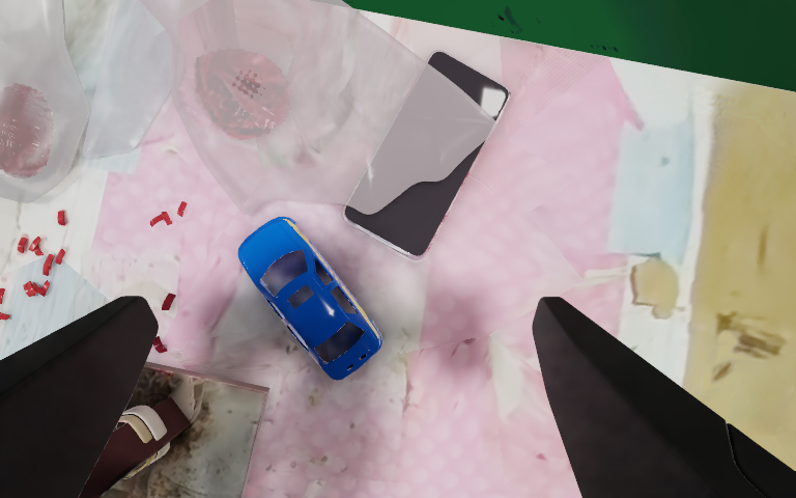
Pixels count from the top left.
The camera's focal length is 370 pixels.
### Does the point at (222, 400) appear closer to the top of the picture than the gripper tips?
no

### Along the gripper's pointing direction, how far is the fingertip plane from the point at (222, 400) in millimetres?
102mm

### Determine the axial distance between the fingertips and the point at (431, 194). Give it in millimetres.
202mm

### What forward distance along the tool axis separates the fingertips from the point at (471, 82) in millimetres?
259mm

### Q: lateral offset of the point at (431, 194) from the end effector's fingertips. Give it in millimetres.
right: 39mm

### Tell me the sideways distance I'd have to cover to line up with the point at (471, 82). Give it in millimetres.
right: 71mm

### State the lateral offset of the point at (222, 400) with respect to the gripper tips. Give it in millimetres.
left: 119mm

